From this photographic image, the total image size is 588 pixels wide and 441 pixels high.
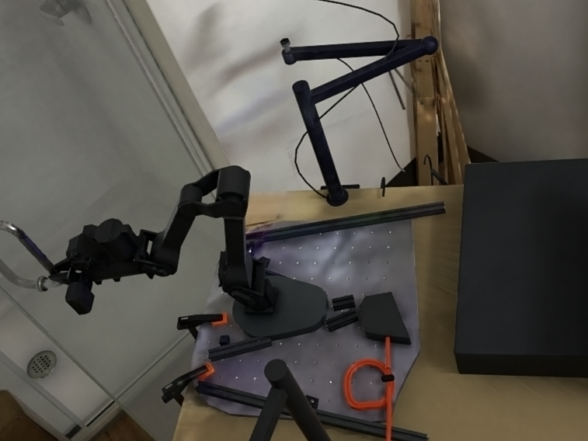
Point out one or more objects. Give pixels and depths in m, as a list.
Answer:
- black wedge-shaped block [380,316]: 1.512 m

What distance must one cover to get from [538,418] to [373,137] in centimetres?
131.3

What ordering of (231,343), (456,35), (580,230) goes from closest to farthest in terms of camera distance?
1. (580,230)
2. (231,343)
3. (456,35)

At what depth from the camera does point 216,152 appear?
212.4 cm

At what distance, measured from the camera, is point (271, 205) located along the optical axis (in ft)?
6.01

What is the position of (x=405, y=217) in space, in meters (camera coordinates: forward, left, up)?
(1.675, -0.245, 0.006)

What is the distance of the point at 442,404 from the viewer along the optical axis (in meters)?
1.41

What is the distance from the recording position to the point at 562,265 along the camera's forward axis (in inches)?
55.78

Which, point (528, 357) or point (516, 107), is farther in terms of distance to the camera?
point (516, 107)

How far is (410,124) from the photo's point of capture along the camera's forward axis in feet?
8.50

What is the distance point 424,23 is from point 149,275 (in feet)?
3.83

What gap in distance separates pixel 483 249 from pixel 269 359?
0.49m

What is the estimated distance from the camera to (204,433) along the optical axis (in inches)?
59.35

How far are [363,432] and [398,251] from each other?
0.41 meters

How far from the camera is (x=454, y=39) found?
233.1cm

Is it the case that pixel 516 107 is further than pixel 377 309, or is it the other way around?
pixel 516 107

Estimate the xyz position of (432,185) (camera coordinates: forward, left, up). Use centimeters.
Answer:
(179.7, -32.8, 8.4)

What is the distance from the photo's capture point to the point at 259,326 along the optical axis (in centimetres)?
158.6
